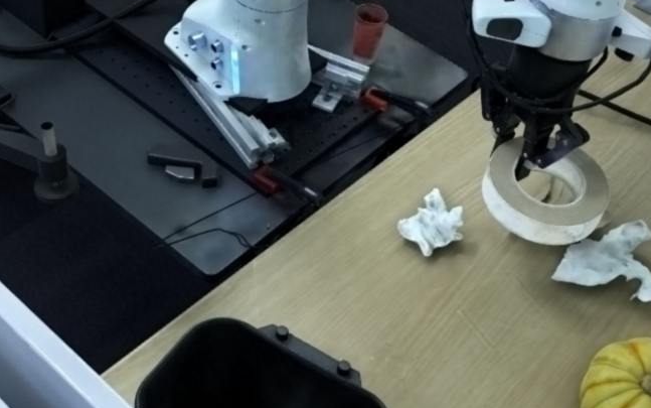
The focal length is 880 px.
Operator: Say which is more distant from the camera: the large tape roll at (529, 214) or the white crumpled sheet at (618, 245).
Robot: the white crumpled sheet
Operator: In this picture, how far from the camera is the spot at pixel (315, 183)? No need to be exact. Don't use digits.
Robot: one hundred twenty-three centimetres
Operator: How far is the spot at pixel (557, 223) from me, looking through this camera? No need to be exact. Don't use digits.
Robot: eighty-eight centimetres
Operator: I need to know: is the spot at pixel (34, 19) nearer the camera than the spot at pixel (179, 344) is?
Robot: no
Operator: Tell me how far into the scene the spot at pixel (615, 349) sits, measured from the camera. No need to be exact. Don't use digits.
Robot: eighty-nine centimetres
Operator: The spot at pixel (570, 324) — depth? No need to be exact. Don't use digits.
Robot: ninety-nine centimetres
